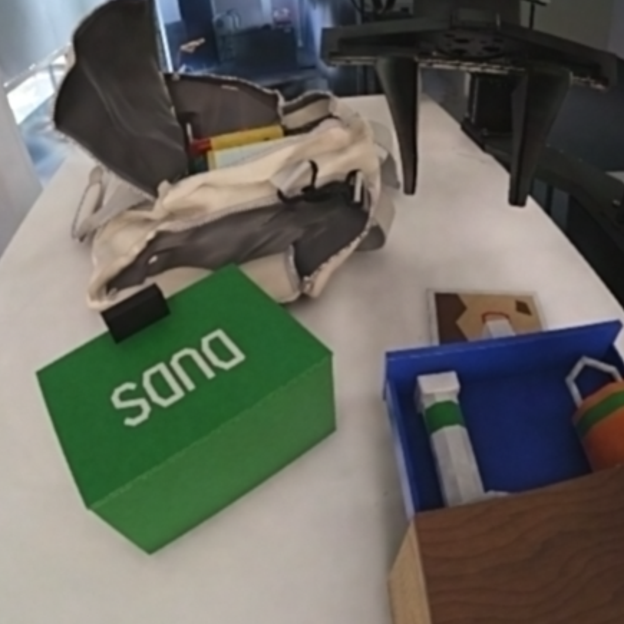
As for the white rod at x=436, y=410 and the spot at pixel x=53, y=330, the farther away is the spot at pixel x=53, y=330.
As for the spot at pixel x=367, y=524 and the spot at pixel x=534, y=607, the farther away is the spot at pixel x=367, y=524.
As for the spot at pixel x=382, y=36 and the spot at pixel x=359, y=476, the farther away is the spot at pixel x=359, y=476.
As for the spot at pixel x=126, y=458 and the spot at pixel x=597, y=544, the farther away is the spot at pixel x=126, y=458.
In the real scene, the spot at pixel x=359, y=476 and the white rod at x=436, y=410 are separated by 4.2 in, point to point.
